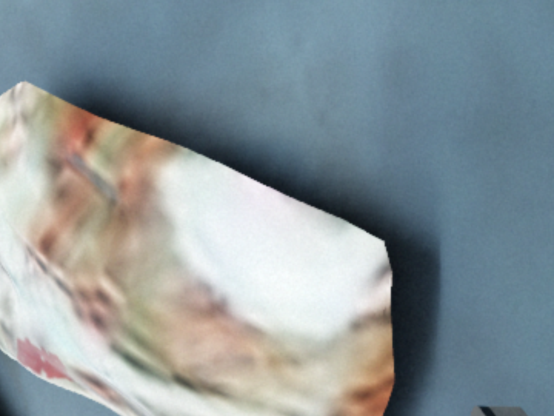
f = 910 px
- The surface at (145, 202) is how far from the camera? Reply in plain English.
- The distance from the camera to the surface at (145, 202) is 22.6 centimeters.
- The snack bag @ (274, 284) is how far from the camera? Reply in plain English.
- The distance from the camera to the snack bag @ (274, 284) is 19.9 centimeters.
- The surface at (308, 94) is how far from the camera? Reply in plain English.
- The distance from the camera to the surface at (308, 94) is 21.7 centimeters.
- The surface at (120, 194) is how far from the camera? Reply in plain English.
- The distance from the camera to the surface at (120, 194) is 23.1 centimeters.
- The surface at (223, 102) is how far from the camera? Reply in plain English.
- The distance from the camera to the surface at (223, 102) is 23.6 centimeters.
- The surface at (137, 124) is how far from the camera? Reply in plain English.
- The distance from the camera to the surface at (137, 124) is 26.1 centimeters.
